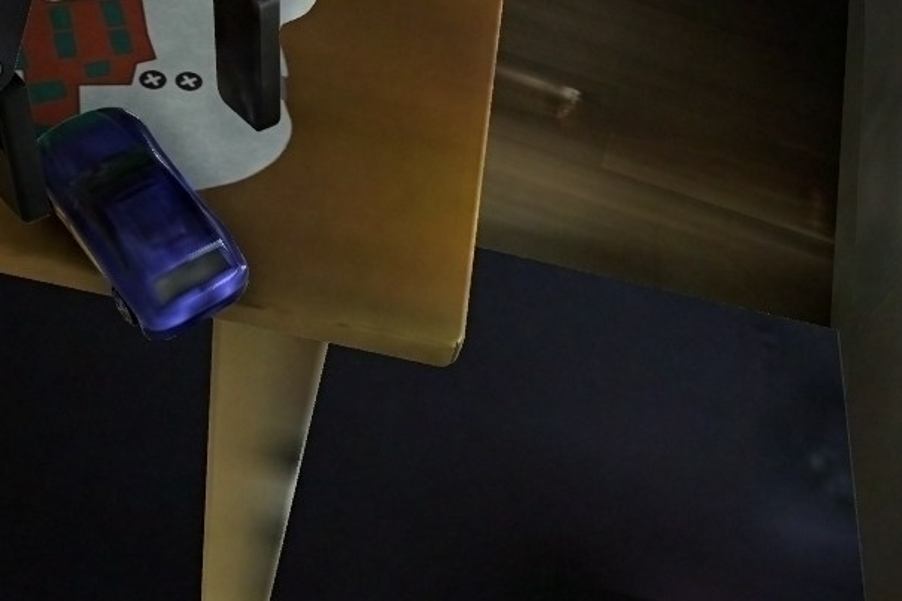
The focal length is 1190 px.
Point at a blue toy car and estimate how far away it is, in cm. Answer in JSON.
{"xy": [197, 273], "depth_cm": 29.2}
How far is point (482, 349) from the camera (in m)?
0.967
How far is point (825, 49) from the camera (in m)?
1.973
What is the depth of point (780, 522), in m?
0.910
